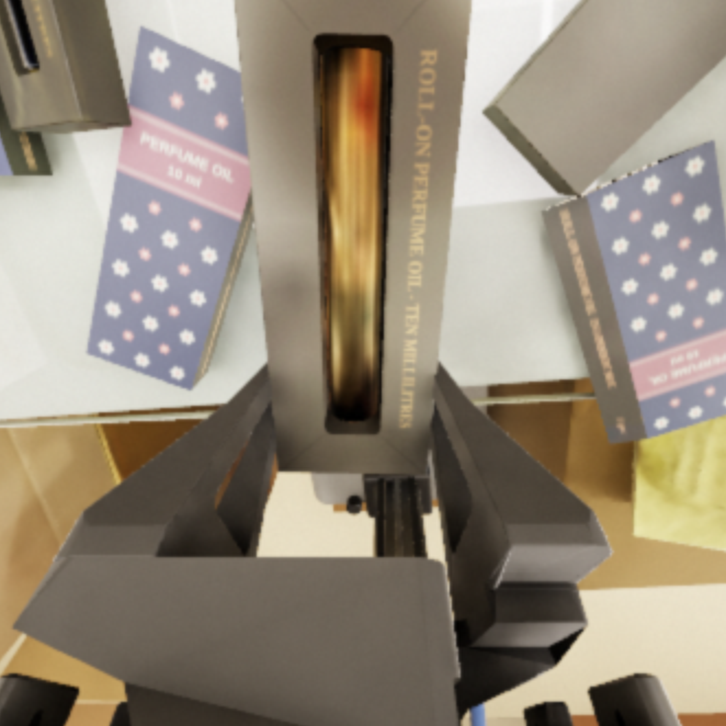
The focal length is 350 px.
The dark grey box @ [661, 55] lies at roughly 0.12 metres from the camera.
Seen from the camera, the spot at [619, 573] lies at a depth of 0.72 metres.
Of the pair the spot at [599, 42] and the blue floral box @ [148, 316], the one farther out is the blue floral box @ [148, 316].
